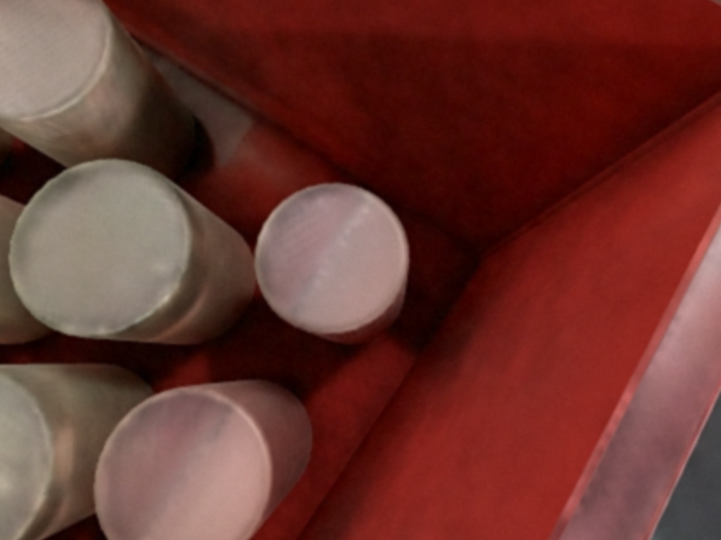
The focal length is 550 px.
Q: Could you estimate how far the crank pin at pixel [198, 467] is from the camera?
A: 15.5 cm
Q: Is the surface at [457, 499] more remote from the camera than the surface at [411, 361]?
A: No
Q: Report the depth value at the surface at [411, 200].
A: 23.3 cm
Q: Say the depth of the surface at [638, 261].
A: 10.3 cm
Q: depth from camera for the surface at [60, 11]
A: 18.0 cm
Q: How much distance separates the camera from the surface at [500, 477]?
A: 10.4 cm
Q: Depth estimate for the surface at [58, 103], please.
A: 17.5 cm
